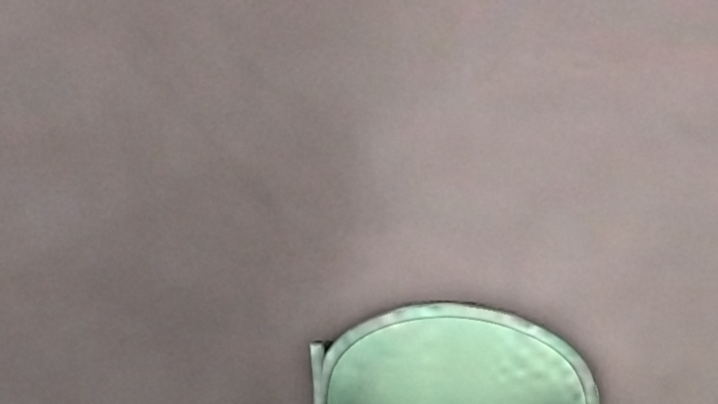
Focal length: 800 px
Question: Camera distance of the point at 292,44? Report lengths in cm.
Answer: approximately 21.1 centimeters

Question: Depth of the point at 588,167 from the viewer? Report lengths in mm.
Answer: approximately 209 millimeters

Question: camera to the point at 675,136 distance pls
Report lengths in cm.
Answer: approximately 20.5 centimeters

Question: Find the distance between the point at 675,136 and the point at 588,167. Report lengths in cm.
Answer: approximately 2.4 centimeters

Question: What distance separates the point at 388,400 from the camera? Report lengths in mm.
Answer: approximately 228 millimeters

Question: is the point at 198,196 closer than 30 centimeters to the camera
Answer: yes

